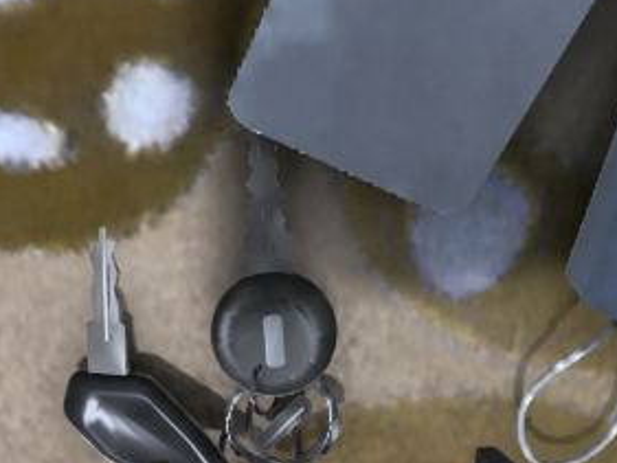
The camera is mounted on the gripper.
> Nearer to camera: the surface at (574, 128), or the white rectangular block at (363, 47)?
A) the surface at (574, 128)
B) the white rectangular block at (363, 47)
B) the white rectangular block at (363, 47)
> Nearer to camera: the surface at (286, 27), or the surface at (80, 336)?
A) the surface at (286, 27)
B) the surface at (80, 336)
A) the surface at (286, 27)
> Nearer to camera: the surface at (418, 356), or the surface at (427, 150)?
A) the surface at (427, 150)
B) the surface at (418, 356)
A) the surface at (427, 150)
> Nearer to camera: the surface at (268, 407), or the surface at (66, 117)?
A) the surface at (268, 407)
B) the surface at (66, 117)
B) the surface at (66, 117)
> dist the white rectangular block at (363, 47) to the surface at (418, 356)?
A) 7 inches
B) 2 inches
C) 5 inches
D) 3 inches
D) 3 inches
